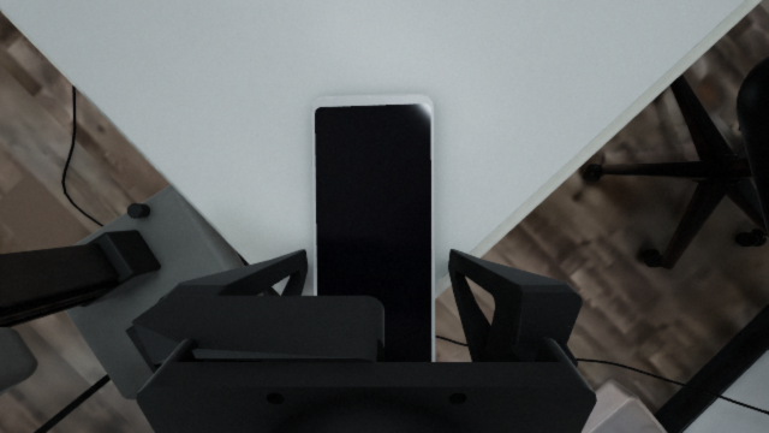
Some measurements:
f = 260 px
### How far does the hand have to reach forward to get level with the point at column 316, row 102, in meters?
Looks like 0.038 m.

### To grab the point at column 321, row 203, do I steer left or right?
The answer is left.

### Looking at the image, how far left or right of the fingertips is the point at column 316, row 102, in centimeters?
Something like 3.9 cm to the left.

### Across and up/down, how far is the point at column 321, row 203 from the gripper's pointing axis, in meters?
The gripper should go 0.036 m to the left and 0.031 m up.

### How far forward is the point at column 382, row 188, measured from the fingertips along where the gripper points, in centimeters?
Around 1.9 cm forward.

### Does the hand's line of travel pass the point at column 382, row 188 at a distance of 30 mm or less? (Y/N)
N

